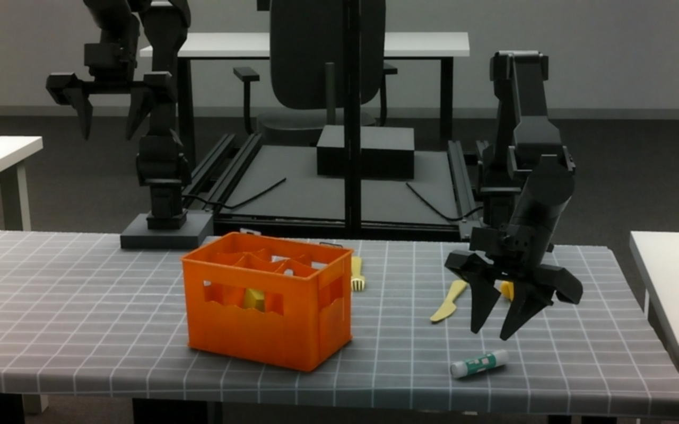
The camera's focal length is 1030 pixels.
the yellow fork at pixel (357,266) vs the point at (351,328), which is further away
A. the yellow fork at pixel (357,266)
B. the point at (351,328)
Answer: A. the yellow fork at pixel (357,266)
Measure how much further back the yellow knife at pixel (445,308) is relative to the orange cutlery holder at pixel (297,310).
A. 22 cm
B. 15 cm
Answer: A. 22 cm
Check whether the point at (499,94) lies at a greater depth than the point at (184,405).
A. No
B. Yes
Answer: A. No
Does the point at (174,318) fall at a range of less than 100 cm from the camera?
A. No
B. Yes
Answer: A. No
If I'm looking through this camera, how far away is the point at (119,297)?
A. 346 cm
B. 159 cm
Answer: B. 159 cm
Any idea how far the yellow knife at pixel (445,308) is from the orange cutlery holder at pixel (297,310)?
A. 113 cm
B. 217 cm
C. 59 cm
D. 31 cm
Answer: D. 31 cm
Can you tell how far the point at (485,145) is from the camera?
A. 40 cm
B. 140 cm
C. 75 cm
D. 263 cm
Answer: D. 263 cm
